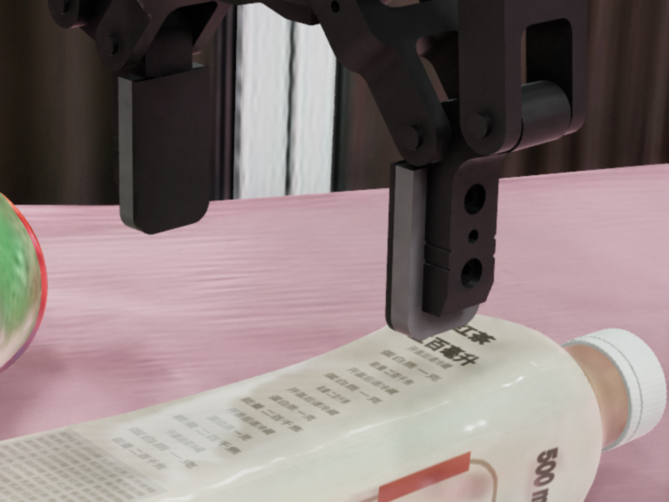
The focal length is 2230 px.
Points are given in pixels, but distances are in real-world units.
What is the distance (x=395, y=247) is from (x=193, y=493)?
0.068 meters

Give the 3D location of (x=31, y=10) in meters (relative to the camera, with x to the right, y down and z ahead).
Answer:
(-0.111, -0.088, 0.816)

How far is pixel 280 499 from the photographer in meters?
0.483

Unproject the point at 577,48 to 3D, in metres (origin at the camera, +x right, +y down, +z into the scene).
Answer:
(0.048, -0.040, 0.436)

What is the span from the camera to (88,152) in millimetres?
845

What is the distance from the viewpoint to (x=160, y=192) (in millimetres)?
521

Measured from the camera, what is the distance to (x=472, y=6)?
425 millimetres

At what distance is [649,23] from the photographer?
3.122ft

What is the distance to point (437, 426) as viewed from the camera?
0.518 m

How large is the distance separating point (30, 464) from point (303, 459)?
0.200 ft

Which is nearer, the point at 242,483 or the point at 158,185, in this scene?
the point at 242,483

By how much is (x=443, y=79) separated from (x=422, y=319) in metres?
0.050

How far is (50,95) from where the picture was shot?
829 millimetres

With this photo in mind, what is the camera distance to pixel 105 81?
0.838 m

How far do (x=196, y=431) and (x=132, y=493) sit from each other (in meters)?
0.036

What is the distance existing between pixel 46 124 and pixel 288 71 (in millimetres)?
99

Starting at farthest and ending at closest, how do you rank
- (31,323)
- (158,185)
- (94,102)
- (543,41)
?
(94,102), (31,323), (158,185), (543,41)

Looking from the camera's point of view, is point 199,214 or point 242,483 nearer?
point 242,483

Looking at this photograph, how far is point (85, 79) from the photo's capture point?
835 millimetres

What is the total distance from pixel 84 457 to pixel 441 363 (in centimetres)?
10.3

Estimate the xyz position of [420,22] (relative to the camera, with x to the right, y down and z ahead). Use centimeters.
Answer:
(1.7, -4.6, 44.9)

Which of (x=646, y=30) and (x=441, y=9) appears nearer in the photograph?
(x=441, y=9)

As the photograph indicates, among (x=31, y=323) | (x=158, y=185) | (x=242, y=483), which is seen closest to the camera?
(x=242, y=483)
